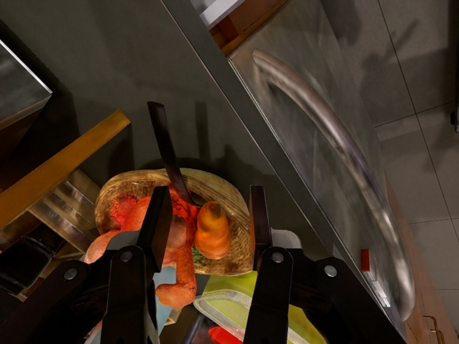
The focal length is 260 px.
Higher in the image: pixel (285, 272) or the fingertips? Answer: The fingertips.
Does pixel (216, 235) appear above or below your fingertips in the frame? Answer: Below.
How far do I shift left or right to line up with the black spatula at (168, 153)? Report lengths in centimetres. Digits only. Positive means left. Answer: 3.5
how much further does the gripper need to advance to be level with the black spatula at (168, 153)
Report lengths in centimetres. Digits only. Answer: 5.3
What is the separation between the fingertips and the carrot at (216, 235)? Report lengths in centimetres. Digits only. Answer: 7.9
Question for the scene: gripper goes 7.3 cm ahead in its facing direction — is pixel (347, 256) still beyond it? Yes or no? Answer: Yes.
